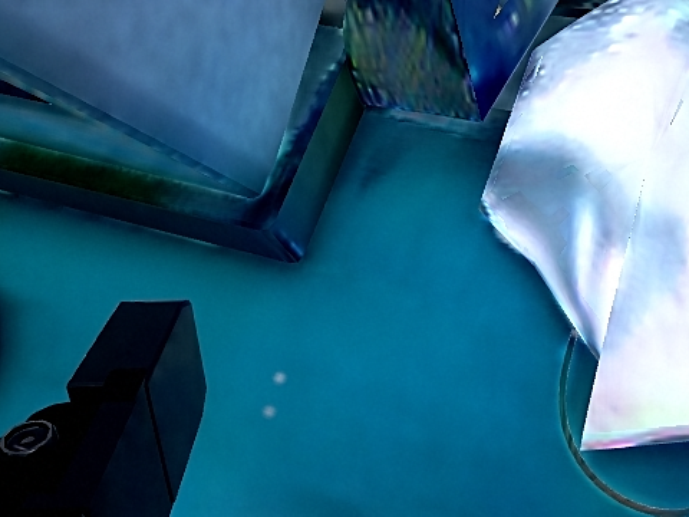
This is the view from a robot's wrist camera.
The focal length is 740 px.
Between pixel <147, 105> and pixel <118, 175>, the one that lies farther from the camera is pixel <118, 175>.
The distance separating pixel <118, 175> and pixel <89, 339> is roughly 0.06 metres.
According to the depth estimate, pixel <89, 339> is 0.27 metres from the camera.
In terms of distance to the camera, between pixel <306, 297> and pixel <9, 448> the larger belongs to pixel <306, 297>.
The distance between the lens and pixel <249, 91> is 0.21 metres.
